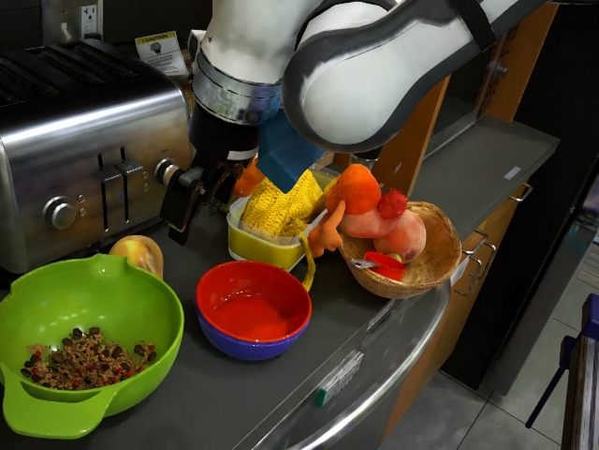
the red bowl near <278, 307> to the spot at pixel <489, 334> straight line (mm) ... 1237
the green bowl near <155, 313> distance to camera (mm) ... 711
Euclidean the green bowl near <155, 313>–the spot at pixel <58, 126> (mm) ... 242
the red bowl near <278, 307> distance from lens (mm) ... 813
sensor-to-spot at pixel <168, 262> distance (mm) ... 870
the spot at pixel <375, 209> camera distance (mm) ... 896
